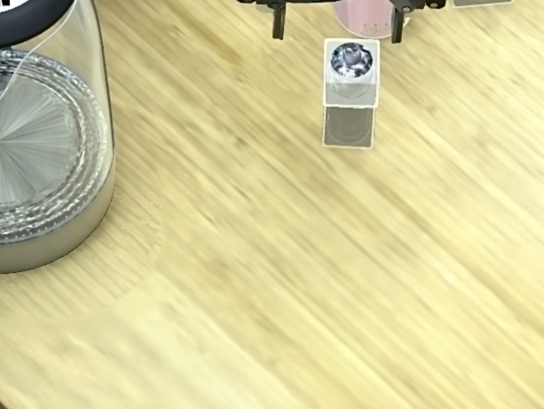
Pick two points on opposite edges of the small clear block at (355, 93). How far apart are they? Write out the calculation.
Real span ≈ 3.7 cm
Endpoints: (323, 93), (378, 94)
Apparent span = √((378 − 323)² + (94 − 93)²) = 55 px
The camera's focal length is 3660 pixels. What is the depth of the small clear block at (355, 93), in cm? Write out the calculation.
Depth = focal length × real span / apparent span = 3660 × 3.7 / 55 = 246.2 cm
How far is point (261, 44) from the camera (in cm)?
255.8
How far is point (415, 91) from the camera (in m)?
2.542
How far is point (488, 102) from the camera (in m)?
2.539
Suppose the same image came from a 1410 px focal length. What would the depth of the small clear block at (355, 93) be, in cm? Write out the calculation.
Depth = focal length × real span / apparent span = 1410 × 3.7 / 55 = 94.9 cm
